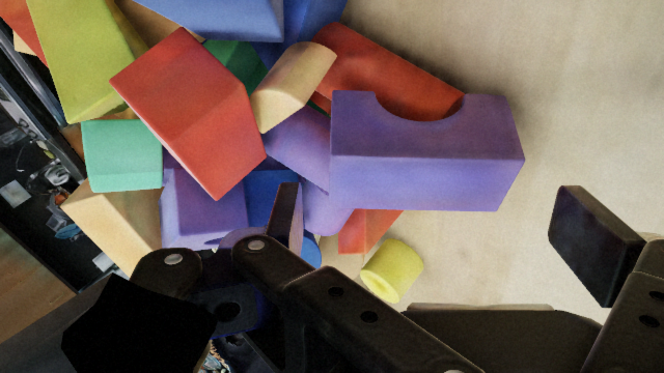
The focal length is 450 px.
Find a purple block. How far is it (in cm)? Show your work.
Position in the image: (420, 174)
Endpoints: (330, 148), (523, 154)
Size in pixels = √((523 - 330)² + (154 - 148)²) = 193 px
True size ≈ 7.6 cm
Distance = focal length · true size / size in pixels = 450 · 7.6 / 193 = 17.7 cm
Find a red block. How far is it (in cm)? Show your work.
Position in the image: (163, 84)
Endpoints: (160, 142), (236, 76)
Size in pixels = √((236 - 160)² + (142 - 76)²) = 101 px
True size ≈ 3.7 cm
Distance = focal length · true size / size in pixels = 450 · 3.7 / 101 = 16.5 cm
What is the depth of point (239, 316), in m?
0.108
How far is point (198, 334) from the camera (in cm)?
1.7
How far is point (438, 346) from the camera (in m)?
0.073
